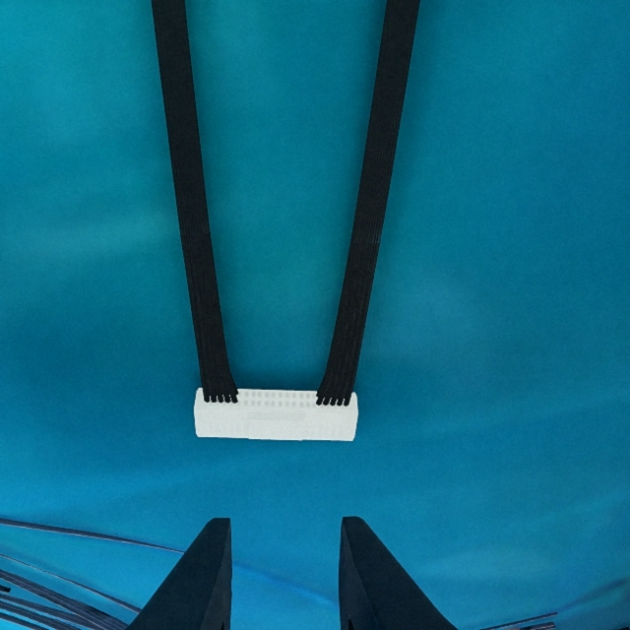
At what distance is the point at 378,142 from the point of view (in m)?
0.09

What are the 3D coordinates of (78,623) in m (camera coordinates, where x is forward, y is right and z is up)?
(0.181, -0.061, -0.079)

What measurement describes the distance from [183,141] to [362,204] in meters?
0.03

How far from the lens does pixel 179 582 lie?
0.08m

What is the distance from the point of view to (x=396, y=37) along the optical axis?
85mm

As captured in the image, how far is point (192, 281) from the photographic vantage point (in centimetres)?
10.9

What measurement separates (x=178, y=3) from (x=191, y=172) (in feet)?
0.07

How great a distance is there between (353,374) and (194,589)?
51mm

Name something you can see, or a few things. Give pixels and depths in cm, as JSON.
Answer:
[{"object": "black cable harness", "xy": [206, 278], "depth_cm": 10.9}]

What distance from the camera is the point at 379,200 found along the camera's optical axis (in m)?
0.10

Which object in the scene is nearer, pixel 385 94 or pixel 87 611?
pixel 385 94

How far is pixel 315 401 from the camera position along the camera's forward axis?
128 millimetres

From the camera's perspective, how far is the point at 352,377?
4.85 inches

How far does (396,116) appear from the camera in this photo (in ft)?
0.30

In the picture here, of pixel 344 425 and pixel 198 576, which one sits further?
pixel 344 425

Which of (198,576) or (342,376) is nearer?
(198,576)

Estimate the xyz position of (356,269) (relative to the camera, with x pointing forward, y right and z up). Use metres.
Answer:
(0.108, 0.006, 0.007)
